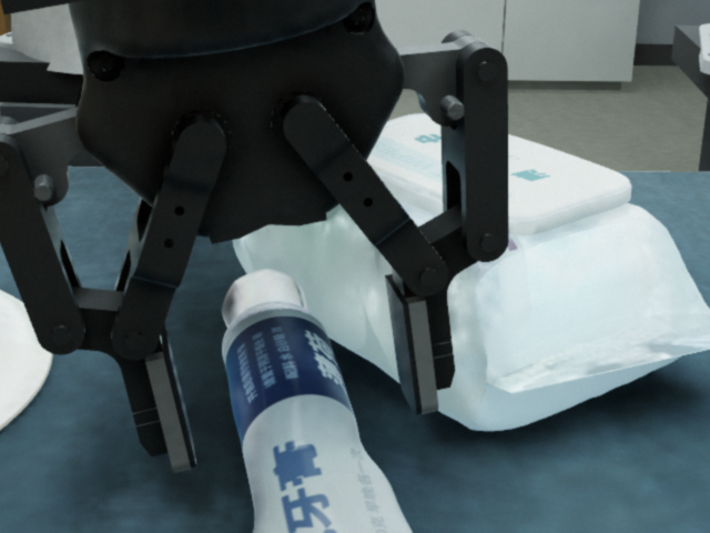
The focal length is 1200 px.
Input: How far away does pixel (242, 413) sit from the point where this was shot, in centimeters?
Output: It's roughly 36.6 centimeters from the lens.
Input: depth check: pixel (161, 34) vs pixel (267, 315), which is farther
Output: Pixel (267, 315).
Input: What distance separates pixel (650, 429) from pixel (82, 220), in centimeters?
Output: It comes to 30.7 centimeters.
